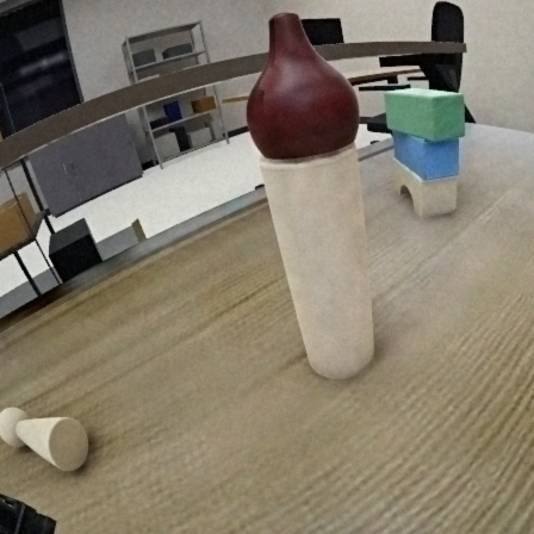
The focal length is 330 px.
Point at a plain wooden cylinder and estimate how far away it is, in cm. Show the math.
Location: (314, 264)
Endpoints: (284, 269), (368, 257)
Span in the image = √((368 - 284)² + (269 - 257)²) = 85 px
Actual span ≈ 2.8 cm
Depth = focal length × actual span / span in the image = 330 × 2.8 / 85 = 10.9 cm
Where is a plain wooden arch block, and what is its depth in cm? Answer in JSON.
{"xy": [442, 193], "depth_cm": 22.2}
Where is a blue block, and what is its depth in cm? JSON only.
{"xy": [434, 153], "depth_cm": 20.4}
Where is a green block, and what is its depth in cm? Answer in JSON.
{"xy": [442, 109], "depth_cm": 18.4}
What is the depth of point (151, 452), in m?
0.107
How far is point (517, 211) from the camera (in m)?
0.217
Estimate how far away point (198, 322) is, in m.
0.175
